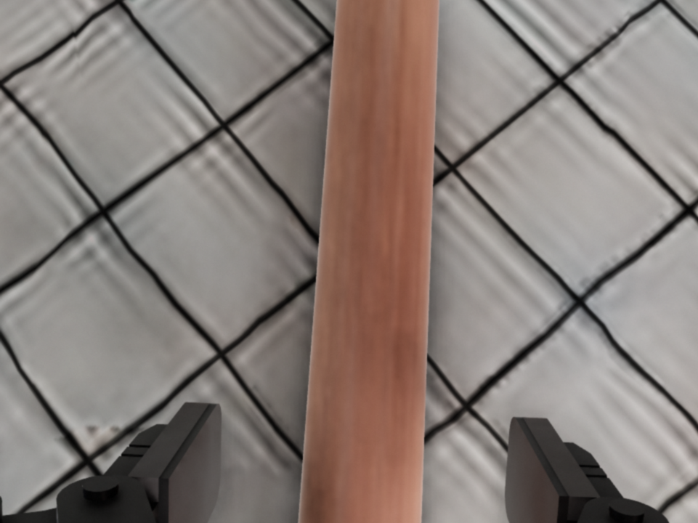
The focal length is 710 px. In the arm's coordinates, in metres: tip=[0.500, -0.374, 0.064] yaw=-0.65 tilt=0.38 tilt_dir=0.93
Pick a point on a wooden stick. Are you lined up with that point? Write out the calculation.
Wooden stick: at (395, 7)
Going straight down, the gripper lands at: (364, 453)
Offset right in the picture: about 0.003 m
Offset up in the picture: about 0.102 m
Picture right, in the arm's axes = (cos(yaw), sin(yaw)) = (cos(-0.65), sin(-0.65)) = (0.796, -0.605)
Picture up, in the arm's axes = (-sin(yaw), cos(yaw)) = (0.605, 0.796)
Move = offset right * picture right + offset up * picture up = 0.003 * (0.796, -0.605) + 0.102 * (0.605, 0.796) = (0.064, 0.079) m
Target = tip + move = (0.500, -0.374) + (0.064, 0.079) = (0.564, -0.295) m
Distance to move = sqrt(0.064^2 + 0.079^2) = 0.102 m
Lined up (within 0.02 m)? 0.102 >= 0.02, so no
